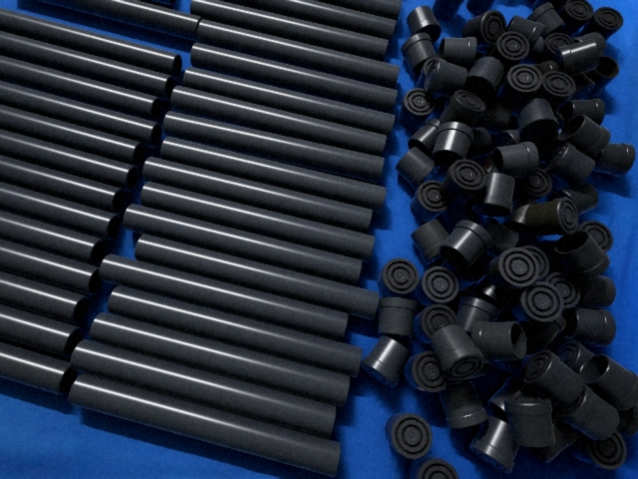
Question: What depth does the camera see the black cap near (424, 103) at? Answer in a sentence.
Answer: It's about 0.429 m away.

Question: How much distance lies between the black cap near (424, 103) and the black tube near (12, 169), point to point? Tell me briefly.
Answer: Best guess: 0.398 m.

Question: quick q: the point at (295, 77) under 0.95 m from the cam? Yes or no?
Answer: Yes.

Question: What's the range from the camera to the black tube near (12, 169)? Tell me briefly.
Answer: 0.381 m from the camera.

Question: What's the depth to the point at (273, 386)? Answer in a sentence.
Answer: Its depth is about 0.346 m.

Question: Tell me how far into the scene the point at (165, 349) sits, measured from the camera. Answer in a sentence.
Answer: Its depth is about 0.343 m.

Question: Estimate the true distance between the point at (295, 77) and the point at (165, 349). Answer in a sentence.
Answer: They're about 0.292 m apart.

